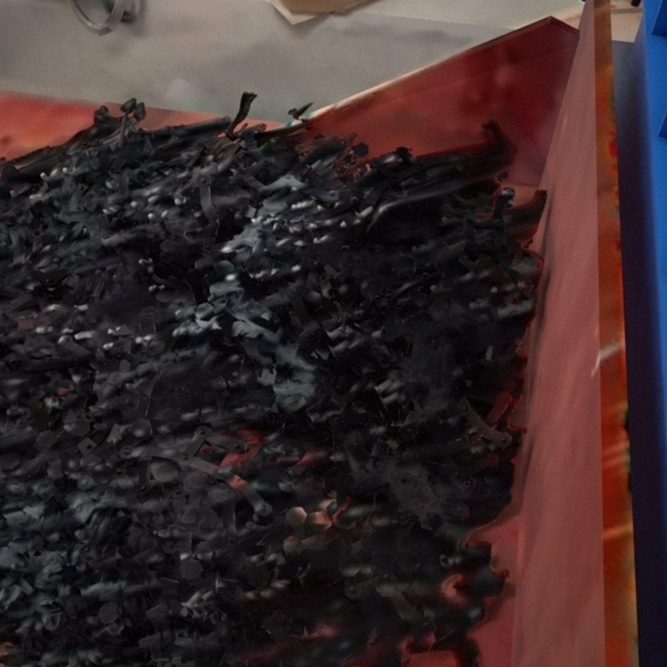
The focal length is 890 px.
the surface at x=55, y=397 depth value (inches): 24
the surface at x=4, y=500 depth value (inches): 22
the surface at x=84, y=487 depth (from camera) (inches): 22
